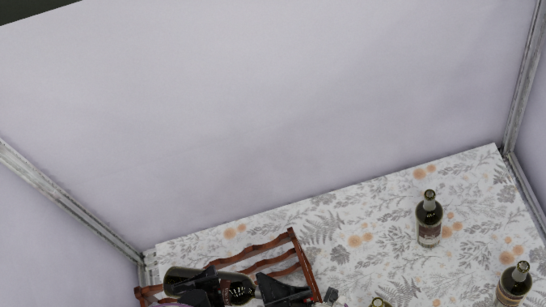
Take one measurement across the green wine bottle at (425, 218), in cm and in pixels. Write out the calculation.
Actual size ≈ 7.2 cm
Endpoints: (415, 218), (443, 218)
Apparent size = 443 - 415 = 28 px
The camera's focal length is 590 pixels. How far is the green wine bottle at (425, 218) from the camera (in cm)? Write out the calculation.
Distance = focal length * actual size / apparent size = 590 * 7.2 / 28 = 151.7 cm
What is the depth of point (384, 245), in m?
1.71
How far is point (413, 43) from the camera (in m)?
1.33
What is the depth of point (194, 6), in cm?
107.9
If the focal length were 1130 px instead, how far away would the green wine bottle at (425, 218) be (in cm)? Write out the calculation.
Distance = focal length * actual size / apparent size = 1130 * 7.2 / 28 = 290.6 cm
